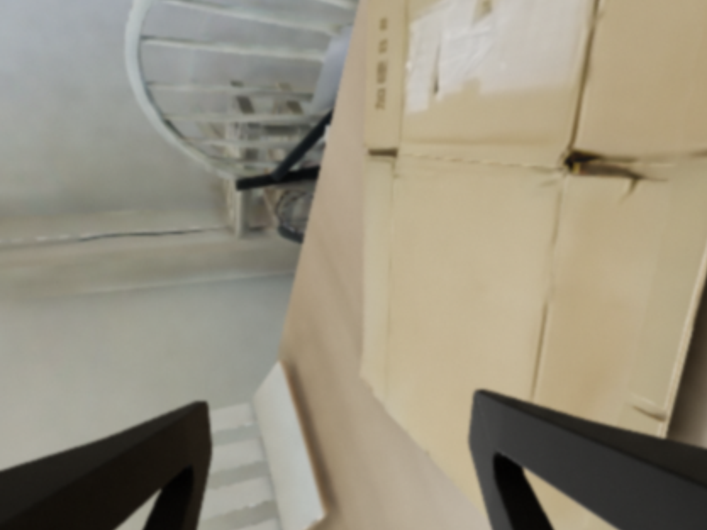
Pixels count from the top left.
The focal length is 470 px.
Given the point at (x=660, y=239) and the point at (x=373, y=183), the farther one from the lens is the point at (x=373, y=183).
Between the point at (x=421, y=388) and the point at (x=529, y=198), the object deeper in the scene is the point at (x=421, y=388).
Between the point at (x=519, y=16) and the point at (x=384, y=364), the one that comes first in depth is the point at (x=519, y=16).
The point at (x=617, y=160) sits 181 millimeters from the camera.
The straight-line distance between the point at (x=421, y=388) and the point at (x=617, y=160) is 190 millimeters.
